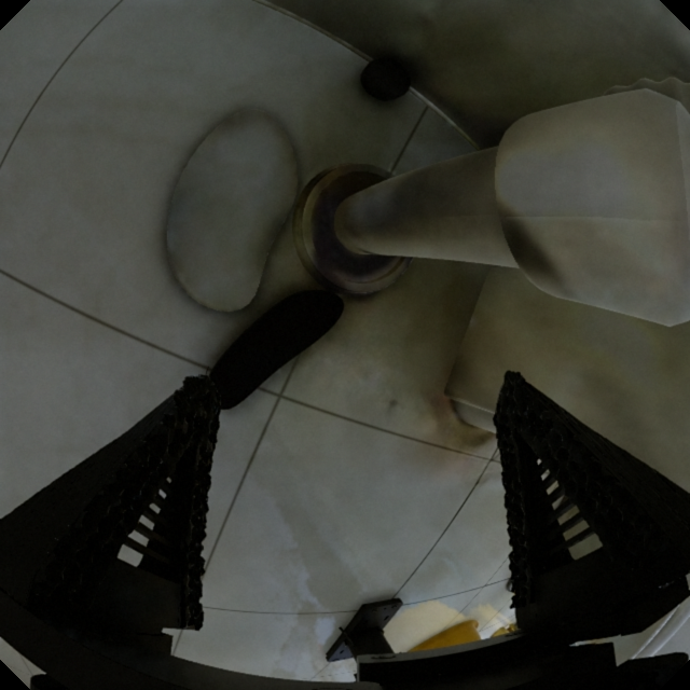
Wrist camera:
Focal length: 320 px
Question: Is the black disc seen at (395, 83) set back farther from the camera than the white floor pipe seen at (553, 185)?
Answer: Yes

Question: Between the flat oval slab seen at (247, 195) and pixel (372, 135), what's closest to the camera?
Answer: flat oval slab seen at (247, 195)

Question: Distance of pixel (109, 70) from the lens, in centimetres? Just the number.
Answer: 13.2

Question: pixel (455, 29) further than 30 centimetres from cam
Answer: No

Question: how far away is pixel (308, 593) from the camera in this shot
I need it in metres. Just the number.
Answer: 0.321

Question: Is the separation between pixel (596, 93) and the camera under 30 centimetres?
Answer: Yes

